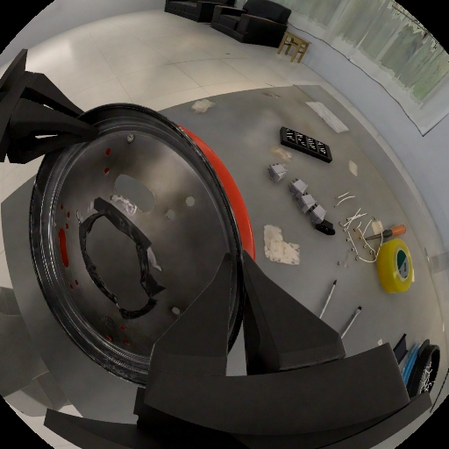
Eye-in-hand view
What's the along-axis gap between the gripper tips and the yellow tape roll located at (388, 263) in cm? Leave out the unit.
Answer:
14
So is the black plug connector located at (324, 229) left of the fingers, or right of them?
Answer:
right
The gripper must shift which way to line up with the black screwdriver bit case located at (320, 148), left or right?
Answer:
right
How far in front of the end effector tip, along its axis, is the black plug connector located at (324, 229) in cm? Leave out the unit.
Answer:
21
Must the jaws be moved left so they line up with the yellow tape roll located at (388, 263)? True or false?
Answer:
false
